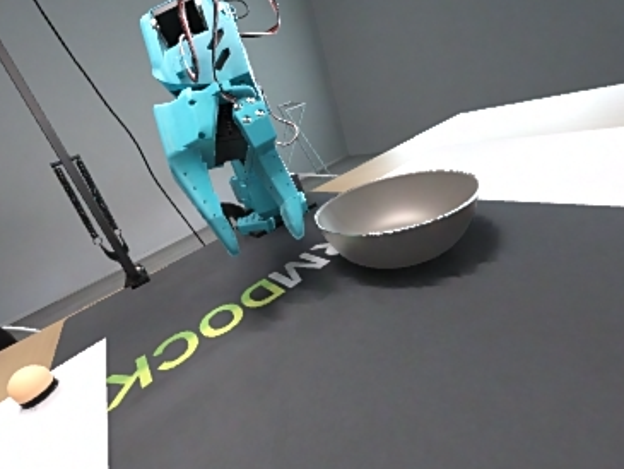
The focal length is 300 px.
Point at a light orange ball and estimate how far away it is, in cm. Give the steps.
Position in the image: (19, 389)
Endpoints: (17, 371), (44, 398)
Apparent span = √((44 - 17)² + (398 - 371)²) = 38 px
True span ≈ 2.7 cm
Distance from the camera = focal length · true span / apparent span = 300 · 2.7 / 38 = 21.3 cm
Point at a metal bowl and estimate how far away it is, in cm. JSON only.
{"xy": [388, 240], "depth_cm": 18.8}
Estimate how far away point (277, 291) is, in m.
0.250
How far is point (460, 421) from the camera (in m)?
0.117
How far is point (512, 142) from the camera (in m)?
0.386
